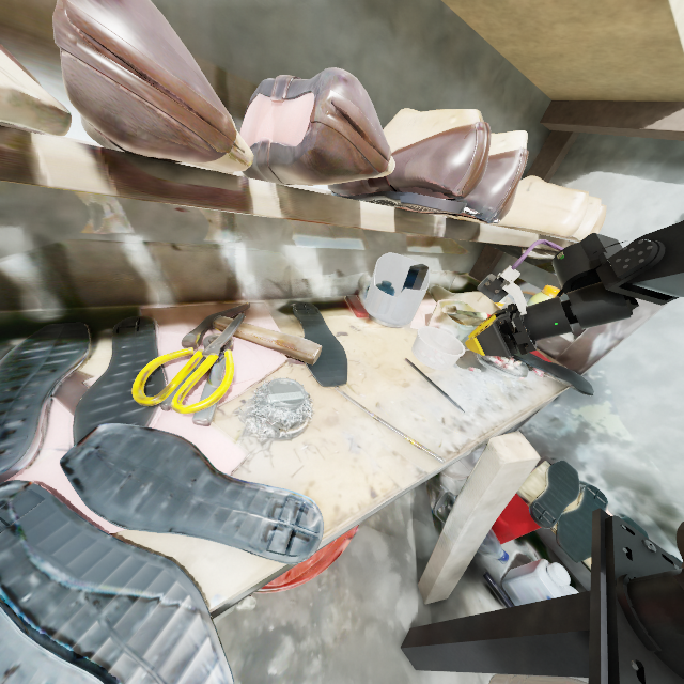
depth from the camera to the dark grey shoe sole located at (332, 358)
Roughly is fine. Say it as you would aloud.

Forty-three centimetres

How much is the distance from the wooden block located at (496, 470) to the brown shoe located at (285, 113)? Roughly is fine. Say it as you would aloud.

Fifty centimetres

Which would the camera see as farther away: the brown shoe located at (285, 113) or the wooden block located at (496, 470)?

The wooden block

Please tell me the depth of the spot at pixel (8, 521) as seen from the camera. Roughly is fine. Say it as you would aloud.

Nineteen centimetres

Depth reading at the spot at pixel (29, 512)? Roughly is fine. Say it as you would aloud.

Nineteen centimetres

